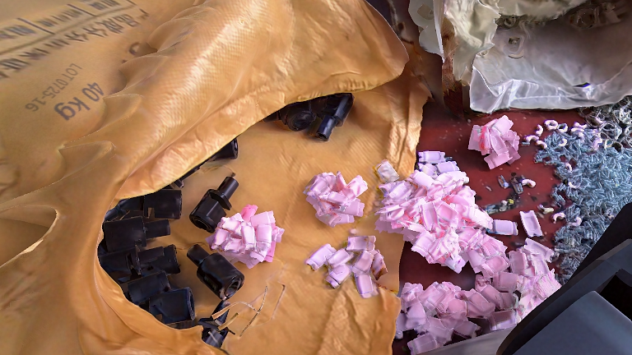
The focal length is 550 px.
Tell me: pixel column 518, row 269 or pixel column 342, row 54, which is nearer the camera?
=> pixel column 518, row 269
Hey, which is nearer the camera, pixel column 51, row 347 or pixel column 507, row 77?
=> pixel column 51, row 347
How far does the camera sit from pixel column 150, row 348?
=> about 36.8cm
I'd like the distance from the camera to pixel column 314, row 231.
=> about 49.4cm
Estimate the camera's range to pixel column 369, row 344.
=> about 41.7cm
